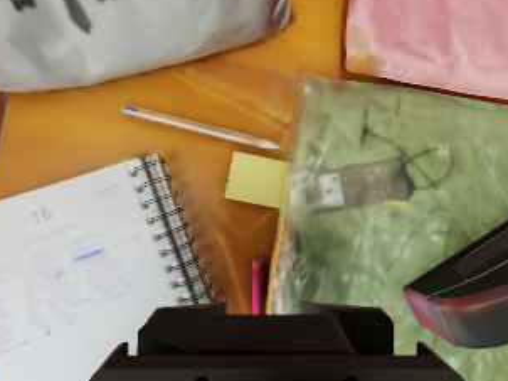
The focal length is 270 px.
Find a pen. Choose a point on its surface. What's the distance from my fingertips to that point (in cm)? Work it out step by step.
Where the fingertips would meet: at (262, 312), depth: about 17.5 cm
Pen: at (204, 128), depth: about 21.3 cm
Ahead = object depth - fingertip depth = 21.3 - 17.5 = 3.8 cm
Right of the fingertips: about -4.4 cm
Down from the fingertips: about -12.3 cm
Total distance = sqrt(ahead^2 + right^2 + down^2) = sqrt(3.8^2 + (-4.4)^2 + (-12.3)^2) = 13.6 cm
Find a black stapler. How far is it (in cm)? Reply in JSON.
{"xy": [483, 305], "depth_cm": 17.3}
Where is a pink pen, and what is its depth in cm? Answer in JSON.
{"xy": [258, 268], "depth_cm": 21.7}
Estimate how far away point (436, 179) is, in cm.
22.5
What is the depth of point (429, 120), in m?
0.23
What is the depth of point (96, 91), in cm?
21.0
